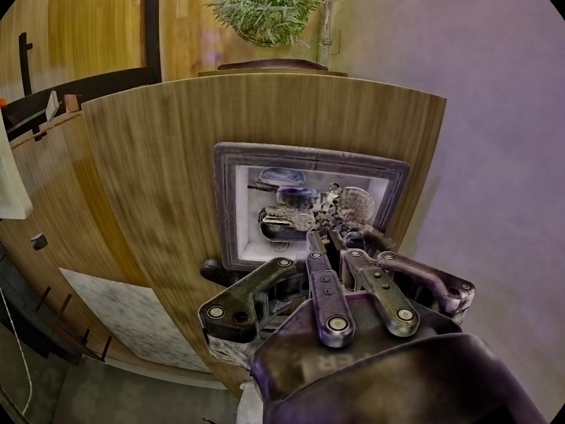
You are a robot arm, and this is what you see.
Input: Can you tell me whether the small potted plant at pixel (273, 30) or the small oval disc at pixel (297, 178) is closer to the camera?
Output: The small oval disc sits closer.
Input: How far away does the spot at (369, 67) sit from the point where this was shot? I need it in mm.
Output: It's roughly 337 mm from the lens.
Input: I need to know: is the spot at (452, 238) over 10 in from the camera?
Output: No.
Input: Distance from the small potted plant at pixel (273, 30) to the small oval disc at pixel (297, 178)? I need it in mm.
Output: 487 mm or so.
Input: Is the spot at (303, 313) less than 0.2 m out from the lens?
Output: Yes.
